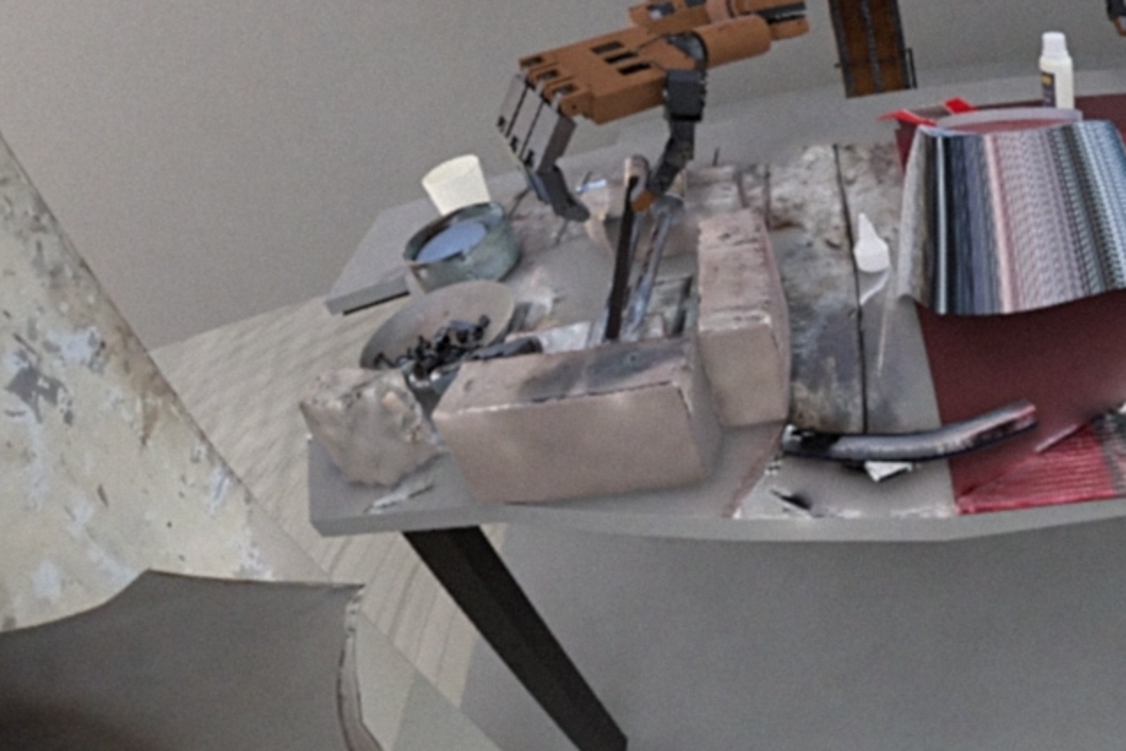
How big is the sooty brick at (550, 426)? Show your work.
Physical size ≈ 23.6 cm
Edge pixels: (445, 441), (712, 404)
Size in the image = √((712 - 445)² + (441 - 404)²) = 270 px
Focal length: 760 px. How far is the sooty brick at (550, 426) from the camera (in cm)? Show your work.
Distance = focal length × physical size / size in the image = 760 × 23.6 / 270 = 66.4 cm
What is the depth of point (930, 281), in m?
0.606
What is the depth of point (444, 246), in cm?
107.2
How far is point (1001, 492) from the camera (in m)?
0.539
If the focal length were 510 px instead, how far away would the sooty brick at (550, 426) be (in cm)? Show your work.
Distance = focal length × physical size / size in the image = 510 × 23.6 / 270 = 44.6 cm
